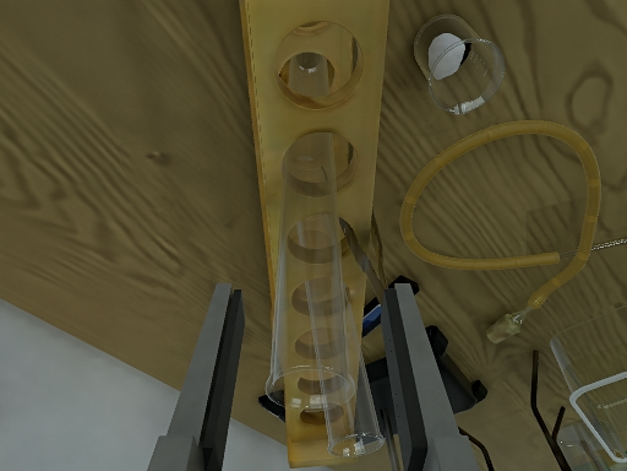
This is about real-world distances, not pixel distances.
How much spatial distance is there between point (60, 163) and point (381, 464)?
571 mm

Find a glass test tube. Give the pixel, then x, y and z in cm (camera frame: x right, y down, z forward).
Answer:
[300, 328], at (-0.3, 2.2, 11.1)

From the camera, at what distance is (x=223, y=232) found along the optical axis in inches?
14.22

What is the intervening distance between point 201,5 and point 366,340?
1.084 feet

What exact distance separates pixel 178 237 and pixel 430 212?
0.643 ft

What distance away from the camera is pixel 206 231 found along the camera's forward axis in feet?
1.18

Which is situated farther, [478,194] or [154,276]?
[154,276]

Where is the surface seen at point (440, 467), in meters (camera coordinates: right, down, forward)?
(0.022, 0.041, 0.082)

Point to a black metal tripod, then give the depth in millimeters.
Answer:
[535,367], 482 millimeters

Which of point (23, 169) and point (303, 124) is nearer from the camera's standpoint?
point (303, 124)

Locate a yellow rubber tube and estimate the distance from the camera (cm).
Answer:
(557, 131), 30.6 cm

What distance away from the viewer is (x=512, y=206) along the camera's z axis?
359mm

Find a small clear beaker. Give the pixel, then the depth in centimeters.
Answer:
(468,91), 25.5 centimeters

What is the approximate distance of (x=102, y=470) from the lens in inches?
16.20

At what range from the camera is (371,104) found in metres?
0.16

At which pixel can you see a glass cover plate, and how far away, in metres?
(549, 236), 0.378 metres

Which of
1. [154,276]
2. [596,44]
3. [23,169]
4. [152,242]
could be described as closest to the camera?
[596,44]

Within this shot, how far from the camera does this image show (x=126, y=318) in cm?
42.2

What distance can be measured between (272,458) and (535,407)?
321 mm

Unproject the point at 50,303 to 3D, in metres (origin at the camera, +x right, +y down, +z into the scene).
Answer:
(-0.228, 0.059, 0.404)

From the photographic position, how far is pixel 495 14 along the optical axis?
265mm

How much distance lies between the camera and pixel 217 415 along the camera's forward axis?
95 millimetres
